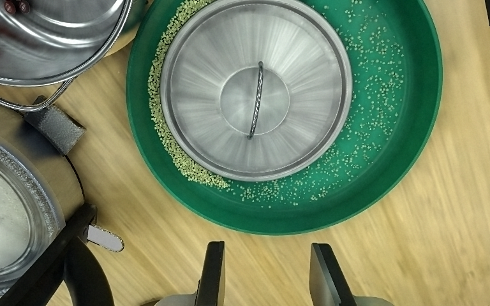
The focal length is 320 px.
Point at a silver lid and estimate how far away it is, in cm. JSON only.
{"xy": [282, 88], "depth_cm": 19.5}
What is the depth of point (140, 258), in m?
0.274
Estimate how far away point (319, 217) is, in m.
0.232
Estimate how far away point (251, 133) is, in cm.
19.6
